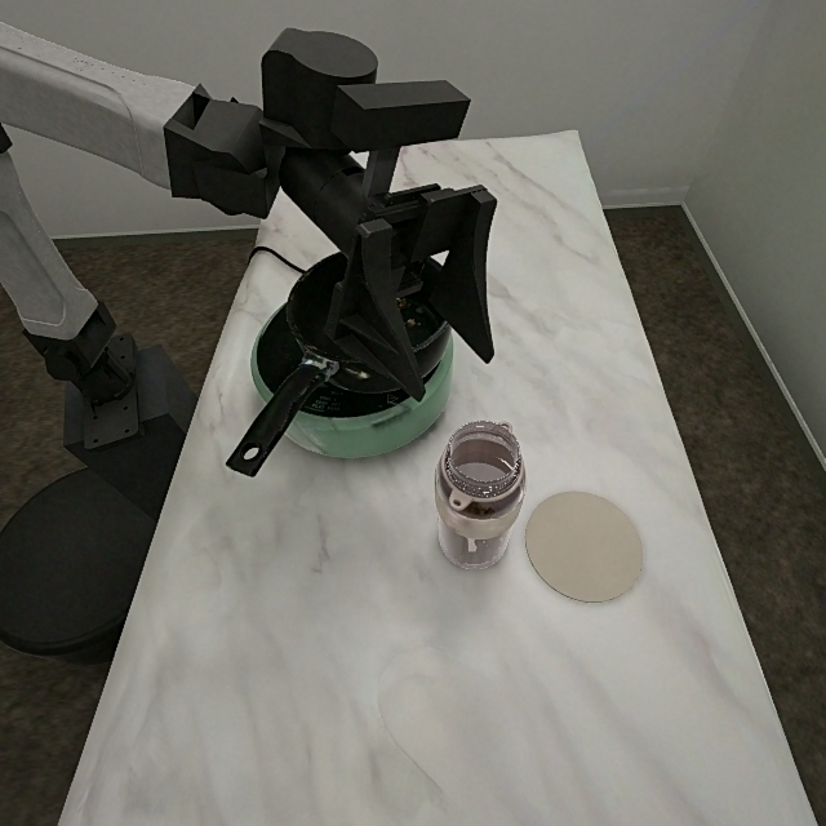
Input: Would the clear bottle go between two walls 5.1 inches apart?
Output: Yes
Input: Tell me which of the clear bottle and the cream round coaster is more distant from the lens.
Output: I'd go with the cream round coaster.
